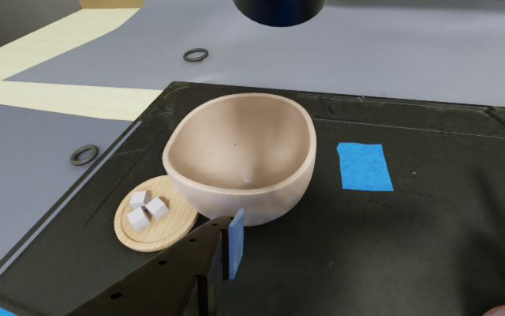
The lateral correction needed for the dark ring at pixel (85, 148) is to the left.
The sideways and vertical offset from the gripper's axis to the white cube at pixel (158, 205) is 8 centimeters to the left and 3 centimeters down.
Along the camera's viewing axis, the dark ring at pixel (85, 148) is 24 centimeters out.
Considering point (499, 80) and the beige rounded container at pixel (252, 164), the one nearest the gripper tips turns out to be the beige rounded container at pixel (252, 164).
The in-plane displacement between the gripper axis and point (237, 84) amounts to 3 centimeters to the left and 7 centimeters up.
